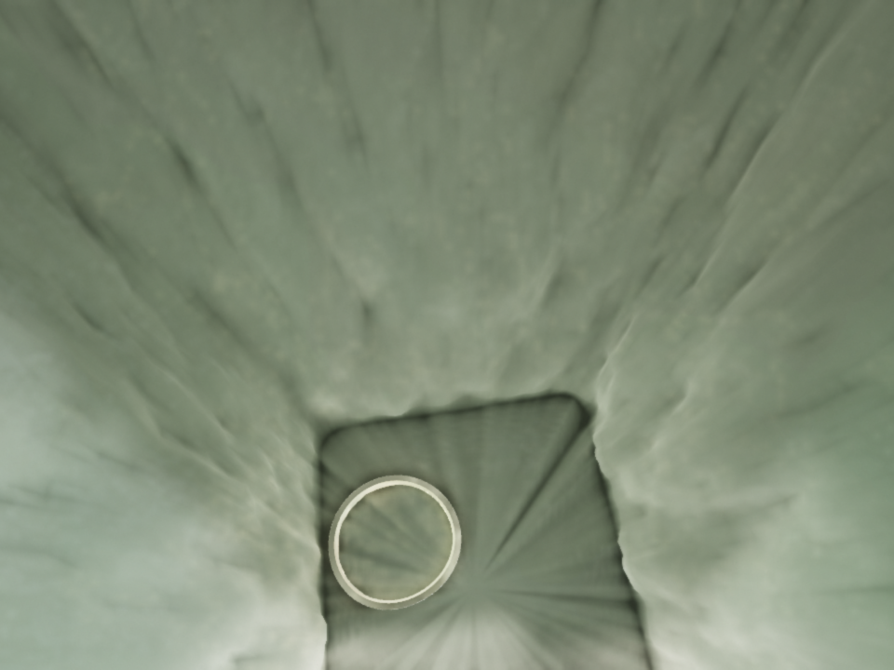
How far off is the tape roll from whoever took this picture? -> 36.6cm.
the tape roll broader than 5cm -> Yes.
